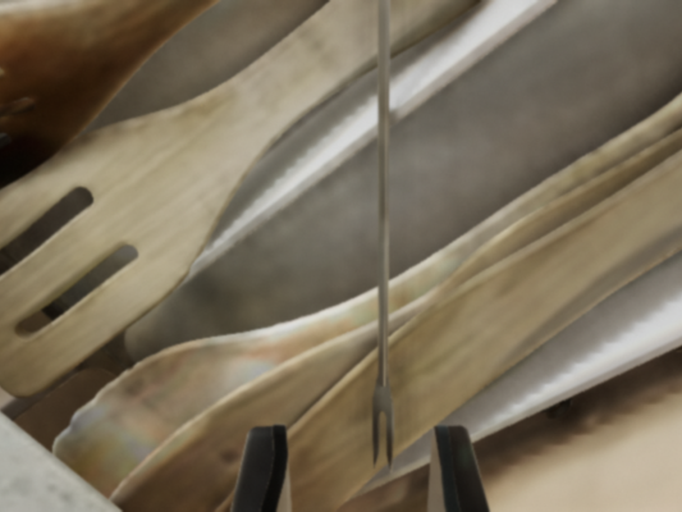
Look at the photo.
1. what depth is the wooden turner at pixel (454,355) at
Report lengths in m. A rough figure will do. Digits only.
0.26
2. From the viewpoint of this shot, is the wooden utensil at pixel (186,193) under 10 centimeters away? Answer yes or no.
No.
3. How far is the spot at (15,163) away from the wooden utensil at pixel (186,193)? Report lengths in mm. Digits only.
51
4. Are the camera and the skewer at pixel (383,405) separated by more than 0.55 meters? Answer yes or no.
No.
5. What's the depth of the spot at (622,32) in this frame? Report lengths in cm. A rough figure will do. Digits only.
24
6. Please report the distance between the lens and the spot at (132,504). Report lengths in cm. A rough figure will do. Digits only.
31
